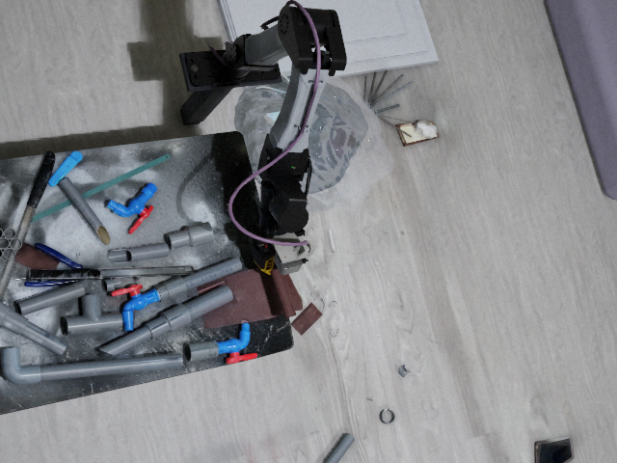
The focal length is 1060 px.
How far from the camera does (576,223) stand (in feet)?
9.282

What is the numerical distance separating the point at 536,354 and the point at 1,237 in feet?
4.572

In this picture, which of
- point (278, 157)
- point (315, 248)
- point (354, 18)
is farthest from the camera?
point (354, 18)

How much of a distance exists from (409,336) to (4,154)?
1022mm

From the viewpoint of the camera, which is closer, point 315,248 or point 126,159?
point 126,159

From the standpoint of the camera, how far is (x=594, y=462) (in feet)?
8.714

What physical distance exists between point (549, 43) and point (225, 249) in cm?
132.2

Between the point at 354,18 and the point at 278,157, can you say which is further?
the point at 354,18

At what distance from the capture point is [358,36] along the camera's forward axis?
2.656 m

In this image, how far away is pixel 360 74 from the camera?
8.755 ft

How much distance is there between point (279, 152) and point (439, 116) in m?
0.940

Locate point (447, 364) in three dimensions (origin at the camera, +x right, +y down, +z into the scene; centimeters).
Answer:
(33.8, 32.1, 255.7)

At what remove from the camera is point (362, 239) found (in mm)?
2550

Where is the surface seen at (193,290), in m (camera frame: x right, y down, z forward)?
(-0.224, 0.115, 2.047)

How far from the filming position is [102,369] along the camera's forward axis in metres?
1.909

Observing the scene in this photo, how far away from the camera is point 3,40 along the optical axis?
7.583 feet

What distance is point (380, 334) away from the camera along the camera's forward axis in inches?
98.56
